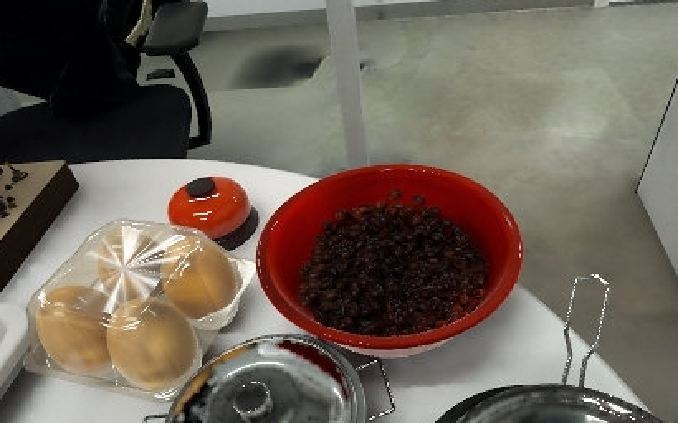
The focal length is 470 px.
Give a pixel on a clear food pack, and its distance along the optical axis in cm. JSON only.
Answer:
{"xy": [164, 294], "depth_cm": 25.9}

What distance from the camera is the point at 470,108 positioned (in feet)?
6.585

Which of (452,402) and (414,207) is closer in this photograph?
(452,402)

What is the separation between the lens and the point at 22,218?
1.358ft

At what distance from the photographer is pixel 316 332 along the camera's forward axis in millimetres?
242

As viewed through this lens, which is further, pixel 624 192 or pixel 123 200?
pixel 624 192

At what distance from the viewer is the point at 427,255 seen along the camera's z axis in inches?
12.70

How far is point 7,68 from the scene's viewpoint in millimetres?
1188

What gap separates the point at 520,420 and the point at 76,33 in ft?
4.280

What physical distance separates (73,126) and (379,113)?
1203 mm

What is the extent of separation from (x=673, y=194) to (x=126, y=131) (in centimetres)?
138.5

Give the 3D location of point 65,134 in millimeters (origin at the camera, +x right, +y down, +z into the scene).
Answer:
(-632, -175, 1179)

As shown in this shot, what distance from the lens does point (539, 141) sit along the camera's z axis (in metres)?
1.752

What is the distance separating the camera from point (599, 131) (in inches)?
69.06

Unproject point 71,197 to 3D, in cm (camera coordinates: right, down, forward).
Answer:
(-25.3, -1.2, 47.9)

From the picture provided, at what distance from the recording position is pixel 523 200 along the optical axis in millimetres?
1501

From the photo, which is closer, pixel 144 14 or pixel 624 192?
pixel 144 14

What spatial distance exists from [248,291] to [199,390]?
0.119m
